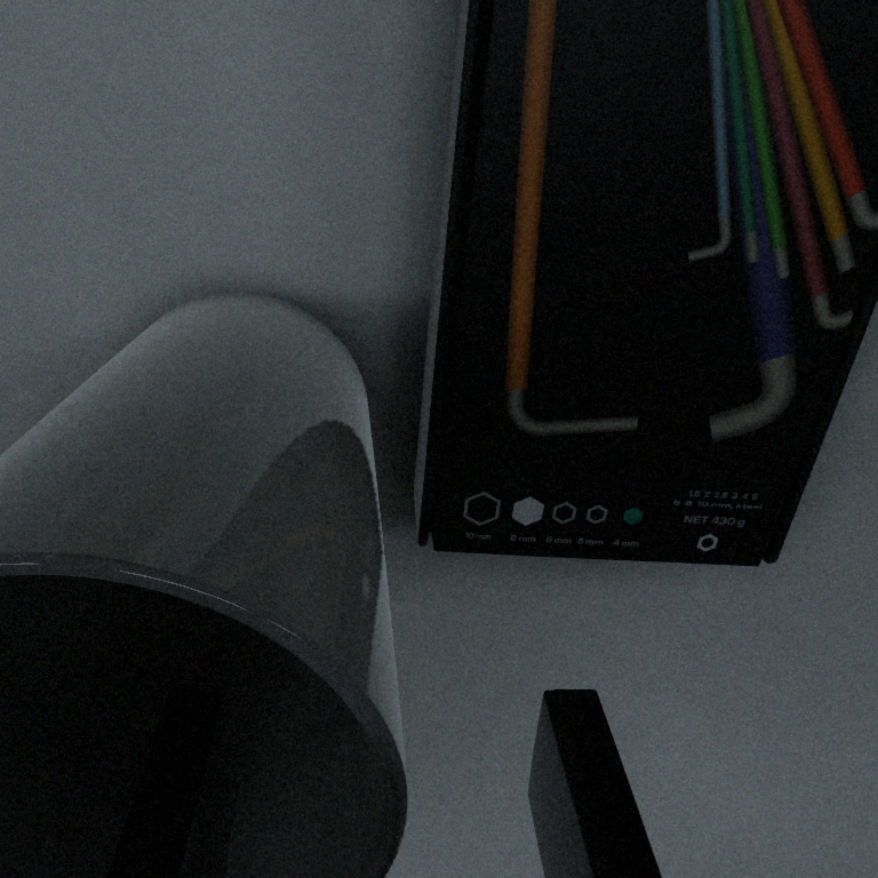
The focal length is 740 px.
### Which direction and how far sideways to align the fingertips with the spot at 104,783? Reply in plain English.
The left/right gap between the gripper fingers and the spot at 104,783 measures 5.4cm left.

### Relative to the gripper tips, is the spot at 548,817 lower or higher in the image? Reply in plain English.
The spot at 548,817 is lower in the image.

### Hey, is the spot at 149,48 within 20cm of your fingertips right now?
yes

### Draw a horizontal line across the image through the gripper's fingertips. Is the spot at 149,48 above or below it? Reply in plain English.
In the image, the spot at 149,48 is above the gripper's fingertips.

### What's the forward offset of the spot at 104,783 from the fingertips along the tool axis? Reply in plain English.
The approach-axis offset between the TCP and the spot at 104,783 is 2.2cm.

